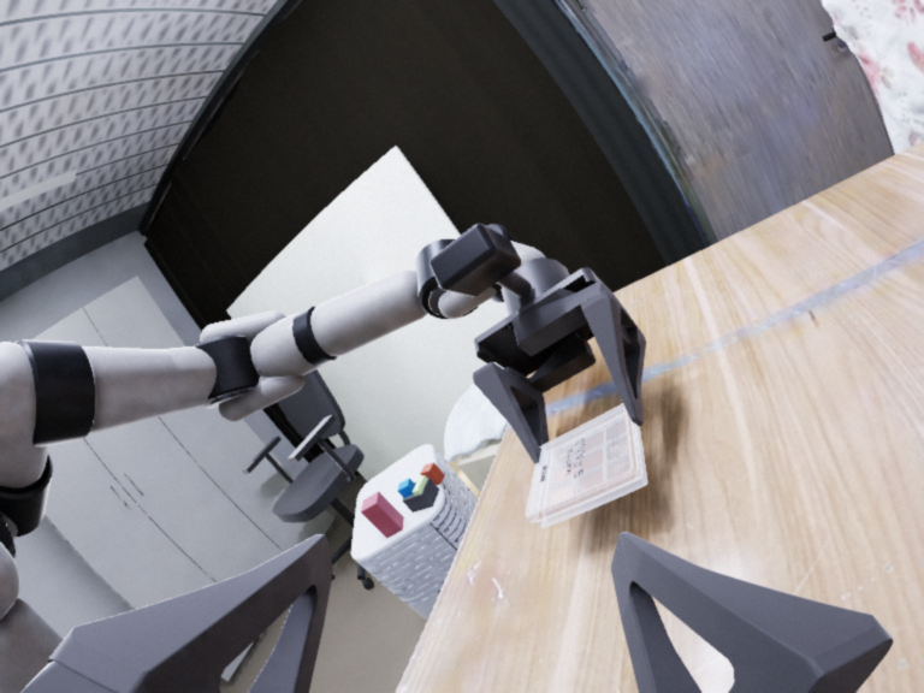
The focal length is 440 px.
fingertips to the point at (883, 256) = Right by 34.2 cm, then up by 9.6 cm, then forward by 15.4 cm.
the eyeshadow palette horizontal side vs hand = Right.
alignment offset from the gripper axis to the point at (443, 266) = Left by 1.4 cm, then up by 6.6 cm.
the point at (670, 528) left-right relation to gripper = Right.
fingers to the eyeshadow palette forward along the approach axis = 12.1 cm.
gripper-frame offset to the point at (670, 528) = Right by 11.3 cm, then down by 6.7 cm, then forward by 8.7 cm.
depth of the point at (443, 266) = 25.5 cm.
